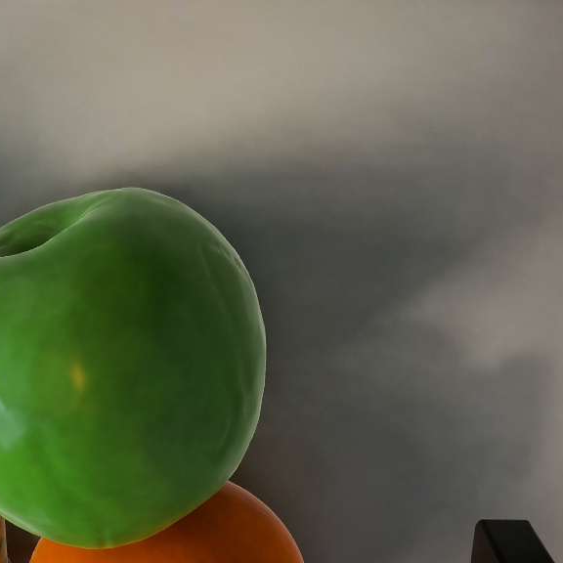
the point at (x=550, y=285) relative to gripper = 98 millimeters to the right, 10 millimeters up, 98 millimeters forward
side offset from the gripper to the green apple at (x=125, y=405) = 10 millimeters to the left
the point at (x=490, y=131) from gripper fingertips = 137 millimeters
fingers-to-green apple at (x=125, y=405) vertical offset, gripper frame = 9 millimeters up
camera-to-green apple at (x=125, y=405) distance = 143 millimeters
